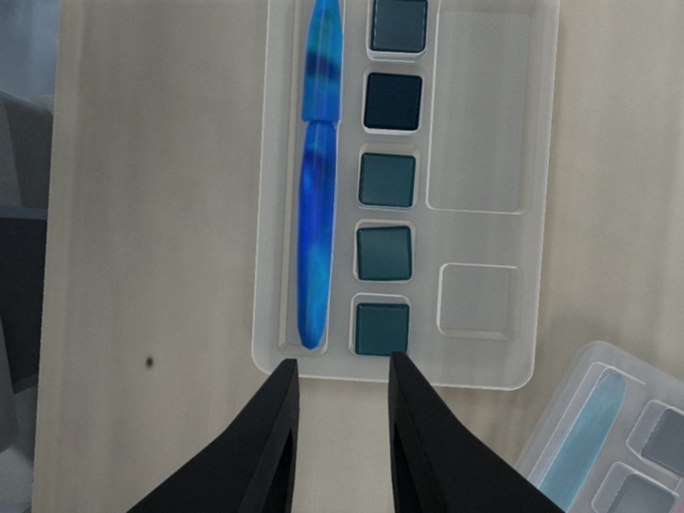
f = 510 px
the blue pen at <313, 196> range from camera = 18.2 cm
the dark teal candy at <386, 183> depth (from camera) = 18.6 cm
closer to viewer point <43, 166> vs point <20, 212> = point <20, 212>
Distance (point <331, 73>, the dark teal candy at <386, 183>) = 4.3 cm
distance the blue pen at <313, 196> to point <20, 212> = 26.6 cm
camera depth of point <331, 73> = 18.1 cm
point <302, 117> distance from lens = 18.5 cm
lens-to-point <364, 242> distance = 18.7 cm
